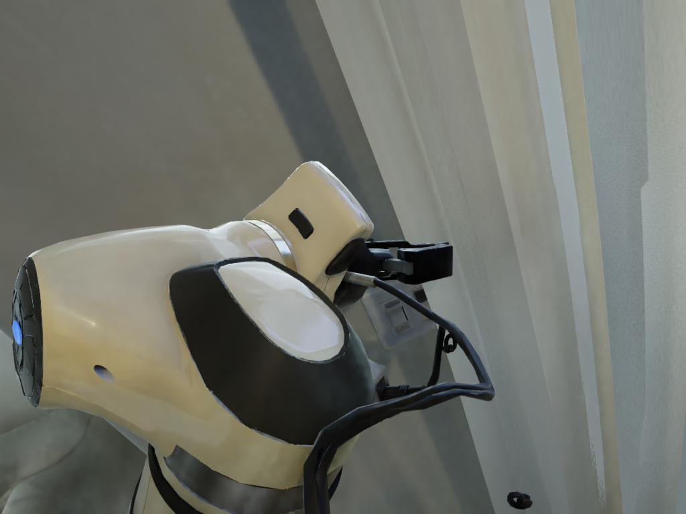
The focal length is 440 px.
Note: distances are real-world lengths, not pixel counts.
Euclidean the spot at pixel (563, 332)–the spot at pixel (174, 41): 52.7 centimeters.
camera depth of the spot at pixel (174, 41): 41.8 centimeters.
spatial distance the spot at pixel (263, 376) to the spot at pixel (475, 397): 8.1 centimeters.
range delta the spot at pixel (413, 231) minus the spot at pixel (263, 376): 27.5 centimeters.
the spot at pixel (37, 481) distance to camera: 162.8 centimeters.
the spot at pixel (475, 397) depth: 16.8 centimeters.
